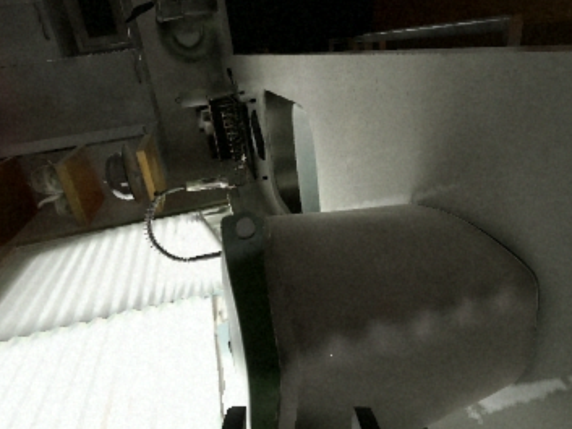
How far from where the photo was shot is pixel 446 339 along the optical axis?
0.820 feet

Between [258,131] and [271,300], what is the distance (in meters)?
1.329

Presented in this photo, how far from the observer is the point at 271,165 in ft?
4.947

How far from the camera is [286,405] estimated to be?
8.33 inches

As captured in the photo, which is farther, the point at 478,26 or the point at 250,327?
the point at 478,26

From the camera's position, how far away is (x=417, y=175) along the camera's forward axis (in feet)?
1.379

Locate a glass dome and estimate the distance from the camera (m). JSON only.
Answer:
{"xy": [115, 157], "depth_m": 1.863}

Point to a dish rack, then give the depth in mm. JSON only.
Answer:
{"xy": [221, 120], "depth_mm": 1811}

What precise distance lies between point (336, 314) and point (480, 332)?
0.106 meters

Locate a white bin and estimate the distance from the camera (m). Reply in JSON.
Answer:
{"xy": [308, 314], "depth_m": 0.236}

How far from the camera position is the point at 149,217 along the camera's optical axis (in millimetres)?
1116

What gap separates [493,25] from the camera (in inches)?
14.64

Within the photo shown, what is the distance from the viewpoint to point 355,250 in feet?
0.955

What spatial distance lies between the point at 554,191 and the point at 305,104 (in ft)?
1.987

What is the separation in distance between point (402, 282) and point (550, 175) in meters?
0.118

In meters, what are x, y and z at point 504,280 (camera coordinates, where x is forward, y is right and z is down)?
(0.270, 0.154, 0.047)

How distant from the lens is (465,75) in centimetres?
31.6

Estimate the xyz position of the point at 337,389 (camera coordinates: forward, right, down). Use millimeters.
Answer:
(230, 32, 106)

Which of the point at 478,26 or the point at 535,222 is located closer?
the point at 535,222

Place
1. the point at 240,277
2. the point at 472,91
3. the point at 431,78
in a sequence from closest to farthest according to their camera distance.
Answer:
the point at 240,277, the point at 472,91, the point at 431,78
